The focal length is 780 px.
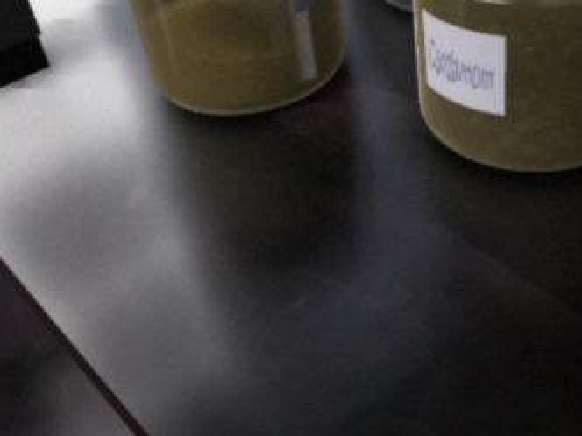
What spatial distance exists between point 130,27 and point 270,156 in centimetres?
15.4

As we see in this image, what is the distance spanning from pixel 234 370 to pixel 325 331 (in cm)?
2.9

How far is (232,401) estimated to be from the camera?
0.22 metres

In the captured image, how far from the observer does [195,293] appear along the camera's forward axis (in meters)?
0.26

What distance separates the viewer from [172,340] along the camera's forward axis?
0.805 feet

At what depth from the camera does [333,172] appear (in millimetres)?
296

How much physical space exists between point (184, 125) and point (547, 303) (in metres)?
0.17

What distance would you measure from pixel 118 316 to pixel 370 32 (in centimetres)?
19.4

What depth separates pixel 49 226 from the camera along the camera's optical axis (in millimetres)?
298

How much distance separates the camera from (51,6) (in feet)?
1.50

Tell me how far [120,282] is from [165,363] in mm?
42

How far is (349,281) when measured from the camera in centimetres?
25.1

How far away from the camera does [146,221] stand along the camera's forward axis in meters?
0.29

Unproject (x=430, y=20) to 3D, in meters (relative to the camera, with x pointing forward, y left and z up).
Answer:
(0.259, -0.047, 0.068)

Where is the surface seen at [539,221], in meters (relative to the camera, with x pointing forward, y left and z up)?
(0.257, -0.084, -0.001)

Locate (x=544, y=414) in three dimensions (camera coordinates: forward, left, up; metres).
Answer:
(0.203, -0.066, -0.051)

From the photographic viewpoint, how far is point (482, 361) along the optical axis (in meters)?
0.22
